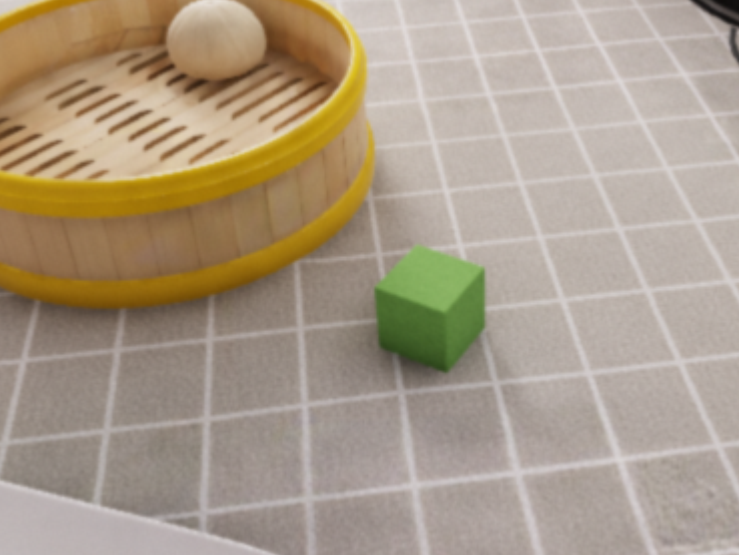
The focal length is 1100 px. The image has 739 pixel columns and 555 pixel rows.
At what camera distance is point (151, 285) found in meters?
0.50

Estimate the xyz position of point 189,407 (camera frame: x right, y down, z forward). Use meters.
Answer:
(-0.072, 0.052, 0.452)

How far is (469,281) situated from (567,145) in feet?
0.56

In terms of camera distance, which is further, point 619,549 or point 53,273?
point 53,273

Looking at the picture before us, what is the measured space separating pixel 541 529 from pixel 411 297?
107mm

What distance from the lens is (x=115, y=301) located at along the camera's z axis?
1.642ft

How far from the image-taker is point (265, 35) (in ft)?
2.08

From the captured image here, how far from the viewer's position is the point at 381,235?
21.00 inches

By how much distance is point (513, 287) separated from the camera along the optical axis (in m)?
0.50

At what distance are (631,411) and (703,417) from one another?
28 mm

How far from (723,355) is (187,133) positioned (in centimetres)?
29.1

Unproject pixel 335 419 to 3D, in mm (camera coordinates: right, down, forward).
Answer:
(-13, 56, 439)

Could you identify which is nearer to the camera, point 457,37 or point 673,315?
point 673,315

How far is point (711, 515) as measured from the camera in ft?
1.27

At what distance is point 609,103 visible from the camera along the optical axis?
61.7 centimetres

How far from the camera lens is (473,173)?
0.57 metres
